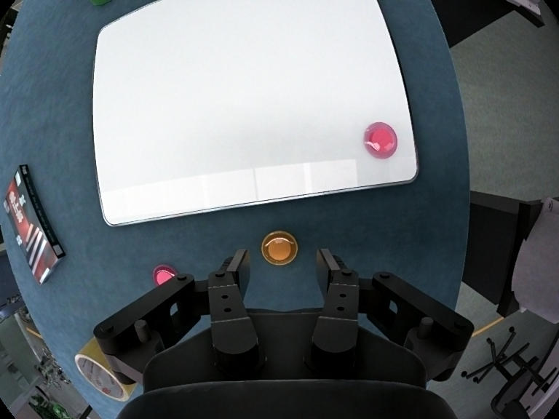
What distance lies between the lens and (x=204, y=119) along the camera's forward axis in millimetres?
170

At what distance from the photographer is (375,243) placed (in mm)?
197

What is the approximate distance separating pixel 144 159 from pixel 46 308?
0.349 meters

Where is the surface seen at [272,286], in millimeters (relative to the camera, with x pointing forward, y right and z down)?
(205, -6, 70)

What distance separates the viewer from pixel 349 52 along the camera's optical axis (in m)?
0.159

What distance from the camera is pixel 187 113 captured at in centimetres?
16.9

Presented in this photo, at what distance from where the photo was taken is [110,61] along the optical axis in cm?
15.6

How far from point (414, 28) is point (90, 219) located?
398mm

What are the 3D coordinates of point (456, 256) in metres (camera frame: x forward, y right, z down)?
(0.201, 0.195, 0.052)

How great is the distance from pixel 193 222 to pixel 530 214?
0.400m

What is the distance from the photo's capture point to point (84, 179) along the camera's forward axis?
0.613 feet

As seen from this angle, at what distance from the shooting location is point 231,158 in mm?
176

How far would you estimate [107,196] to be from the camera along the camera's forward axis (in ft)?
0.594

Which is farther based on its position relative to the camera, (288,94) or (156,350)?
(288,94)

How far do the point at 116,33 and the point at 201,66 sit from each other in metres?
0.125

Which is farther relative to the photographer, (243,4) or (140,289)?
(140,289)

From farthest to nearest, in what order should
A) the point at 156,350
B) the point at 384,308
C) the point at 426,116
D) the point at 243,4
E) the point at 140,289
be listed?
the point at 140,289
the point at 426,116
the point at 243,4
the point at 384,308
the point at 156,350
